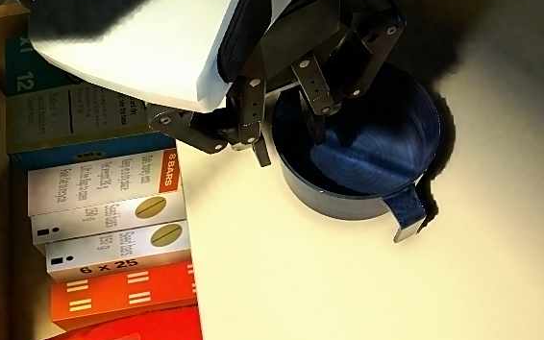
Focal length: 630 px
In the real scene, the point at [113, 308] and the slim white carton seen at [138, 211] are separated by 0.09 metres, point to point.
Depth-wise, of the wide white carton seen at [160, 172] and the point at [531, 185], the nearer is the point at [531, 185].
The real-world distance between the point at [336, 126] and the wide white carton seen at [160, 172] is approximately 0.20 metres.
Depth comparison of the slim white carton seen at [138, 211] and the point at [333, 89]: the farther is the slim white carton seen at [138, 211].
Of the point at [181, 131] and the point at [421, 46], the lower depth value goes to the point at [181, 131].
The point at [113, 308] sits 0.54 metres from the camera.
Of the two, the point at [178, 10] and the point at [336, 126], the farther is the point at [336, 126].
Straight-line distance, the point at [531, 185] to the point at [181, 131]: 0.26 metres.
